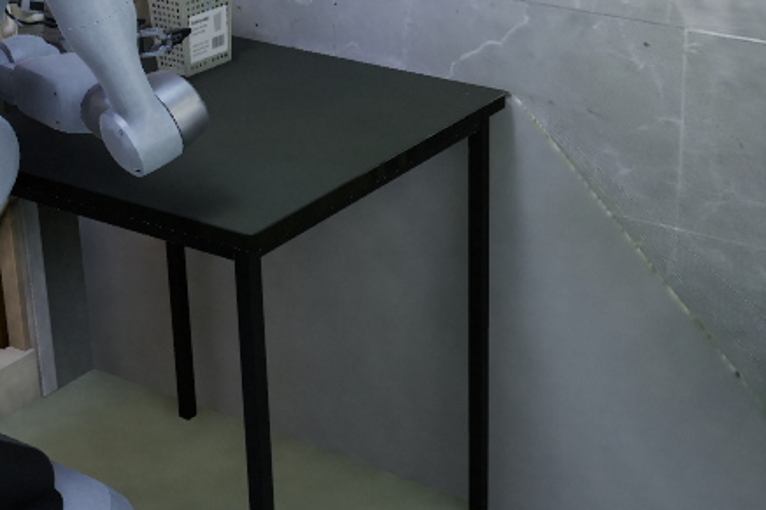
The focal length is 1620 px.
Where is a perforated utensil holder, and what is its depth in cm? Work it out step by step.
Position in the image: (212, 39)
Endpoints: (151, 21), (231, 8)
Size in the image = √((231 − 151)² + (21 − 8)²) = 81 px
Physical size ≈ 12.7 cm
Depth = focal length × physical size / size in the image = 1620 × 12.7 / 81 = 254.0 cm
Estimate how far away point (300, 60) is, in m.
2.51
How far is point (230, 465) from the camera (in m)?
2.80
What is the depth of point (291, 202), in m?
2.00
